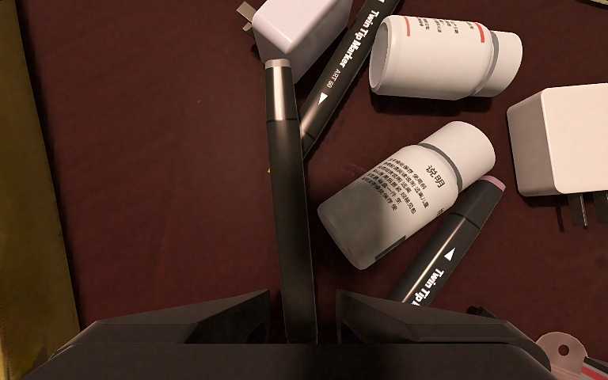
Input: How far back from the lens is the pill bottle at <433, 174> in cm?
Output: 11.3cm
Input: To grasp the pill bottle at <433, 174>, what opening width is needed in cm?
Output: 3.3cm
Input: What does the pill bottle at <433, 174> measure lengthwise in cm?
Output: 7.9cm
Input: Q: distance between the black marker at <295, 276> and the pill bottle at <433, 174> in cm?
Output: 7.2cm
